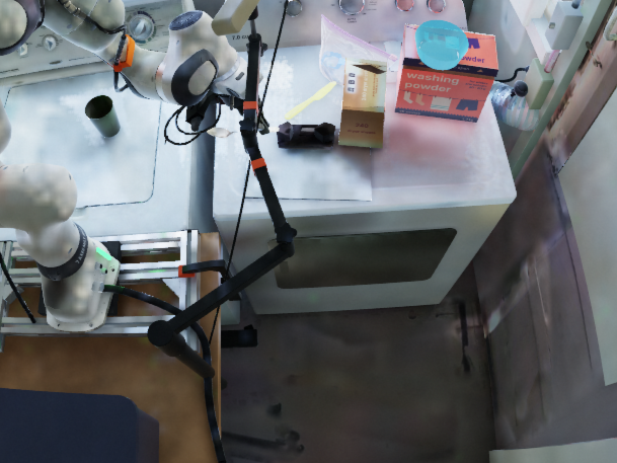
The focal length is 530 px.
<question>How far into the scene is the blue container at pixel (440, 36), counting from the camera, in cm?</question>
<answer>About 111.1cm.</answer>
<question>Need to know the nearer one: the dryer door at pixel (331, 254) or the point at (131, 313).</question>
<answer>The point at (131, 313) is closer.</answer>
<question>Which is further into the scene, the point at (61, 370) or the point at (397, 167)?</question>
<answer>The point at (397, 167), it's more distant.</answer>
